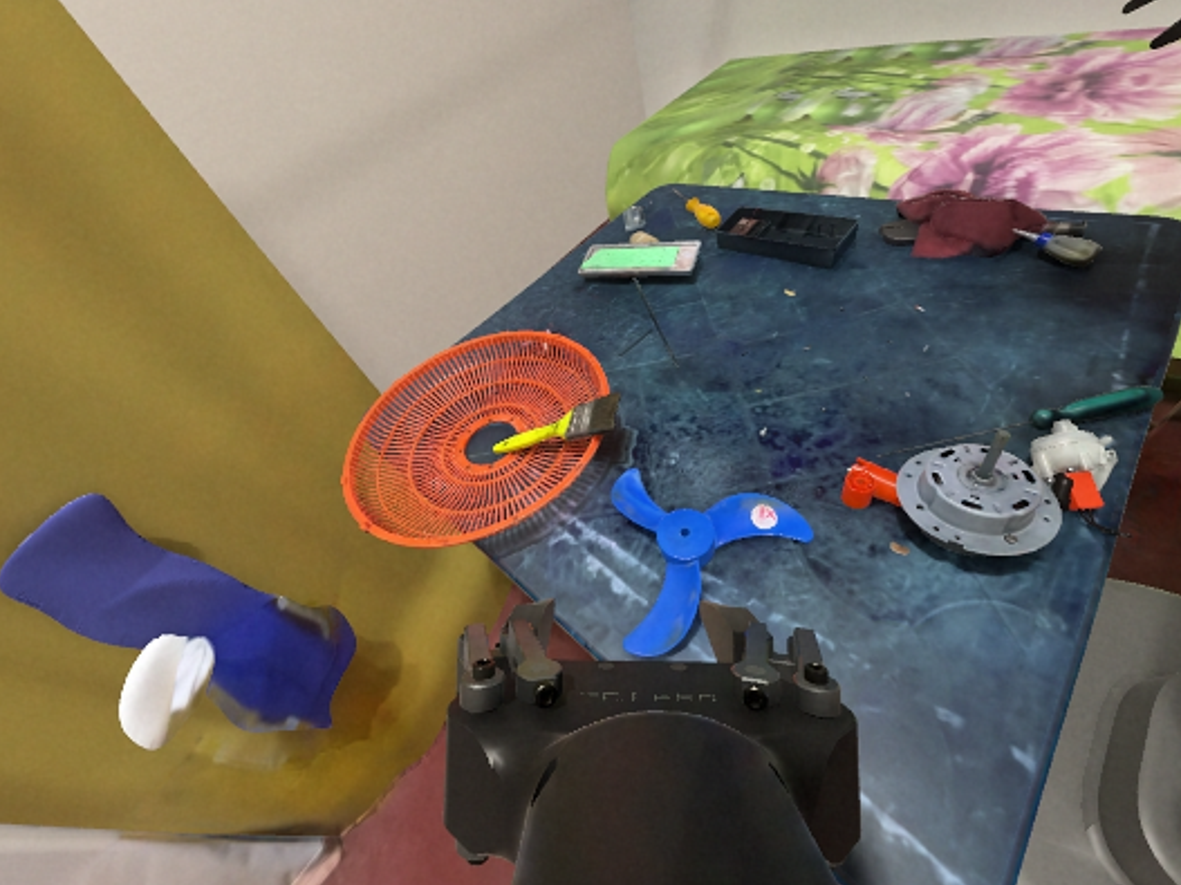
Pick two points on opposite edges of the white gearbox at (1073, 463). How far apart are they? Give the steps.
Real span ~ 7.8 cm
Endpoints: (1065, 421), (1086, 522)
Apparent span = sqrt((1086 - 1065)**2 + (522 - 421)**2) = 103 px
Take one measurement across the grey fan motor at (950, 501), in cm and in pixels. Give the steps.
Real span ~ 7.9 cm
Endpoints: (940, 448), (960, 553)
Apparent span = sqrt((960 - 940)**2 + (553 - 448)**2) = 107 px
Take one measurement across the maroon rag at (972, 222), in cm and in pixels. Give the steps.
Real span ~ 7.4 cm
Endpoints: (972, 193), (972, 255)
Apparent span = 255 - 193 = 62 px
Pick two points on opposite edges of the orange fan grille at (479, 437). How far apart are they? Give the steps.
Real span ~ 31.9 cm
Endpoints: (345, 499), (606, 380)
Apparent span = sqrt((606 - 345)**2 + (499 - 380)**2) = 287 px
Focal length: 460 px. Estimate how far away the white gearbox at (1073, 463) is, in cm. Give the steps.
Distance from the camera = focal length * real span / apparent span = 460 * 7.8 / 103 = 34.8 cm
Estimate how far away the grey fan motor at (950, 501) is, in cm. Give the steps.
Distance from the camera = focal length * real span / apparent span = 460 * 7.9 / 107 = 34.0 cm
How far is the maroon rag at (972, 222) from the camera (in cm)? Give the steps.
Distance from the camera = focal length * real span / apparent span = 460 * 7.4 / 62 = 54.9 cm
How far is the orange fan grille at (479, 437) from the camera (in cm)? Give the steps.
Distance from the camera = focal length * real span / apparent span = 460 * 31.9 / 287 = 51.1 cm
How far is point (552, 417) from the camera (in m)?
0.571
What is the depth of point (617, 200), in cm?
158.9
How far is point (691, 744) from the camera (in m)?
0.071
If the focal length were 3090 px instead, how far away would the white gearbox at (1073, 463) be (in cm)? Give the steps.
Distance from the camera = focal length * real span / apparent span = 3090 * 7.8 / 103 = 234.0 cm
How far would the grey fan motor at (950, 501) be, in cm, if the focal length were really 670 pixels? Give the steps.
Distance from the camera = focal length * real span / apparent span = 670 * 7.9 / 107 = 49.5 cm
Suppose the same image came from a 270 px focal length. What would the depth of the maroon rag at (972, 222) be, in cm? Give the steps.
Distance from the camera = focal length * real span / apparent span = 270 * 7.4 / 62 = 32.2 cm
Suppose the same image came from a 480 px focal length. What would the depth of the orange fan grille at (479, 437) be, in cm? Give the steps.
Distance from the camera = focal length * real span / apparent span = 480 * 31.9 / 287 = 53.4 cm
